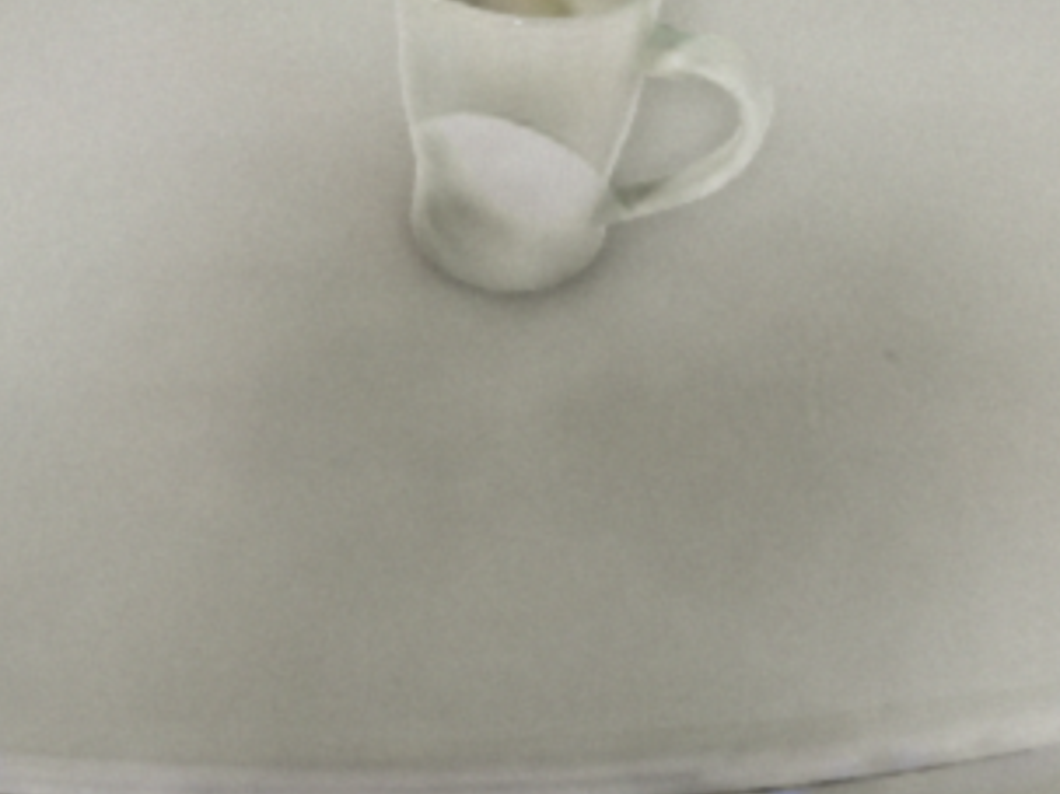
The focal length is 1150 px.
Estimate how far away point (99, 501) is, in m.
0.30
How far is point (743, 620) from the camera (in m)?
0.27
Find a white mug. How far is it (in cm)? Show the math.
Pixel: (540, 82)
Endpoints: (403, 90), (758, 59)
Apparent span = sqrt((758 - 403)^2 + (90 - 59)^2) = 356 px
Physical span ≈ 9.2 cm
Depth = focal length * physical span / apparent span = 1150 * 9.2 / 356 = 29.7 cm
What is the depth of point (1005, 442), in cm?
30.1
